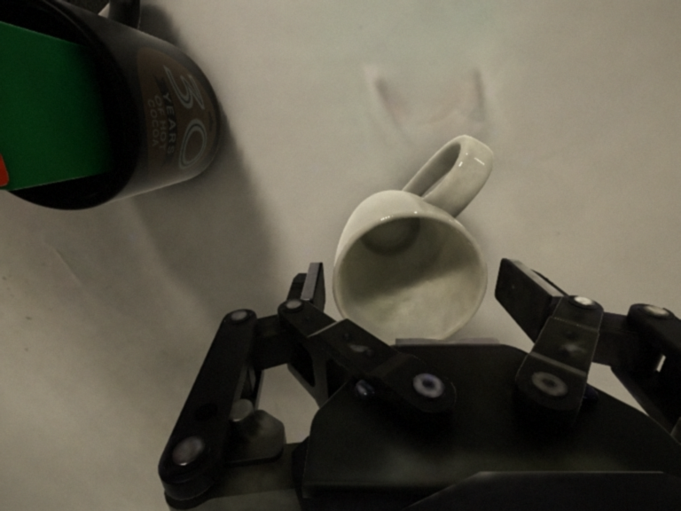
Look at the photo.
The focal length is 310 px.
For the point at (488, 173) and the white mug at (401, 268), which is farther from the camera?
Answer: the white mug at (401, 268)
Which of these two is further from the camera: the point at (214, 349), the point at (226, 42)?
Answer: the point at (226, 42)
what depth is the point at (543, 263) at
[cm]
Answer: 24.5 centimeters
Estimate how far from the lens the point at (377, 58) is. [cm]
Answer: 19.5 centimeters
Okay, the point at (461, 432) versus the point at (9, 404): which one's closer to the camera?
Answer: the point at (461, 432)
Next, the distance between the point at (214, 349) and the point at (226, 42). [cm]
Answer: 19.5 centimeters
